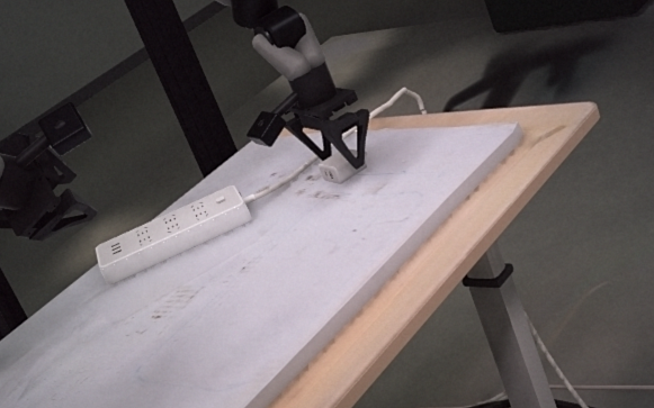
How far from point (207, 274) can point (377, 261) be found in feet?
0.831

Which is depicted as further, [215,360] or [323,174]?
[323,174]

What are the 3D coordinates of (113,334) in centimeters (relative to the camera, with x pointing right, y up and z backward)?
(-26.3, -16.1, -144.7)

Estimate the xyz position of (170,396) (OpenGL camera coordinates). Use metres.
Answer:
(-0.168, -0.206, -1.260)

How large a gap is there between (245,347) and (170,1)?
1.846 metres

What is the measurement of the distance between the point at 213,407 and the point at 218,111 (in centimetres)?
196.3

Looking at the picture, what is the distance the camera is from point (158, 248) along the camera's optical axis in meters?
1.583

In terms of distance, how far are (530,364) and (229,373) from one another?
625mm

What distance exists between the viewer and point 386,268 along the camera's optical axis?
1.358 m

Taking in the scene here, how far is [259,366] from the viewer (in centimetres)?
124.7

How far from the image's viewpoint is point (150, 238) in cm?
160.0

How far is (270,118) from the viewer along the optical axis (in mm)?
1536

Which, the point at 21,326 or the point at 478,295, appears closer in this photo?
the point at 21,326

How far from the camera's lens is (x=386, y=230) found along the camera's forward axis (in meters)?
1.428

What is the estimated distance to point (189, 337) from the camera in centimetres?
136.5

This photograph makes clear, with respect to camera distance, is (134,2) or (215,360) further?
(134,2)

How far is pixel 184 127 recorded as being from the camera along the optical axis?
3109 mm
